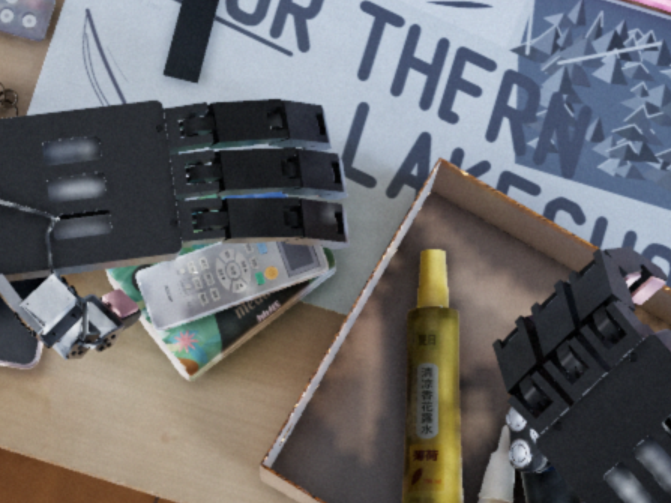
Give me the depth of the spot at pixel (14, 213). 1.91 metres
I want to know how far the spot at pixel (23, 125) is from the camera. 1.92 metres
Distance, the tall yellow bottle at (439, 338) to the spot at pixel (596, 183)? 0.18 metres
